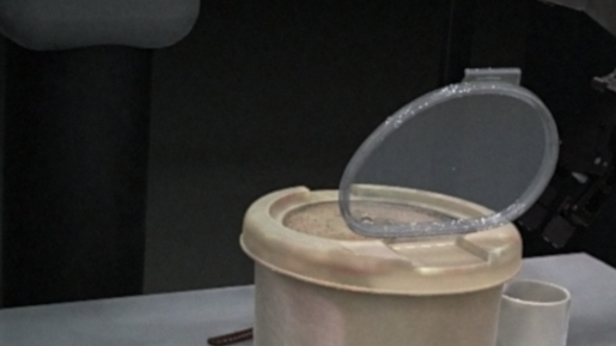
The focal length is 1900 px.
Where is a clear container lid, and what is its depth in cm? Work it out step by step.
Location: (459, 146)
Edges: (315, 283), (556, 130)
Size in the image = sqrt((556 - 315)^2 + (283 - 130)^2) = 285 px
True size: about 19.4 cm
Depth = focal length * true size / size in the image = 1900 * 19.4 / 285 = 129.3 cm
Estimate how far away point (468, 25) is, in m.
3.172
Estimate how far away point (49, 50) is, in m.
1.612
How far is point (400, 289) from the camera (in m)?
1.280
